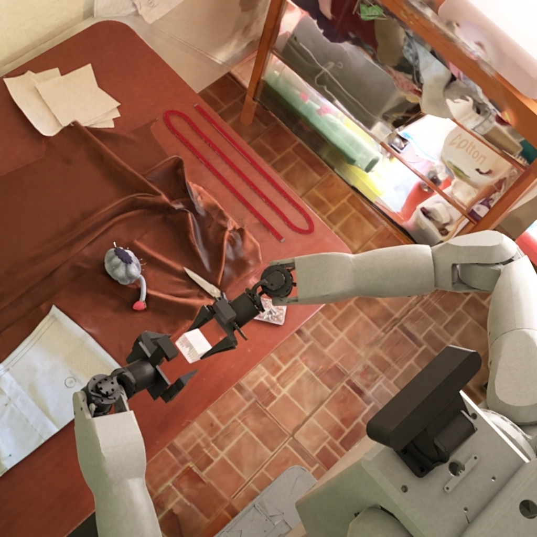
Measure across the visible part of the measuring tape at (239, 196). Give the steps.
Actual size ≈ 46.9 cm
Edge pixels: (178, 111), (299, 232)
Size in the image = √((299 - 178)² + (232 - 111)²) = 171 px
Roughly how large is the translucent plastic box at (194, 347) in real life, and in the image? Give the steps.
Actual size ≈ 5.7 cm
Edge pixels: (184, 333), (201, 356)
Size in the image = √((201 - 184)² + (356 - 333)²) = 29 px
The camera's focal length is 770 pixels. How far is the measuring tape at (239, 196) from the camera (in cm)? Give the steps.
Depth = focal length · actual size / size in the image = 770 · 46.9 / 171 = 211.2 cm
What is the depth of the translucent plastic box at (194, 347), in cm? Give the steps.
Depth = focal length · actual size / size in the image = 770 · 5.7 / 29 = 151.3 cm
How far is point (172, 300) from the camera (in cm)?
183.5
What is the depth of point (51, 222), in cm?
187.7
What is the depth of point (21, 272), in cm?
180.9
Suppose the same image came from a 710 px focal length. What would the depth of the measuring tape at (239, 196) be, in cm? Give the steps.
Depth = focal length · actual size / size in the image = 710 · 46.9 / 171 = 194.7 cm
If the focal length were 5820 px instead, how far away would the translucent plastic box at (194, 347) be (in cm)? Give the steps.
Depth = focal length · actual size / size in the image = 5820 · 5.7 / 29 = 1143.9 cm
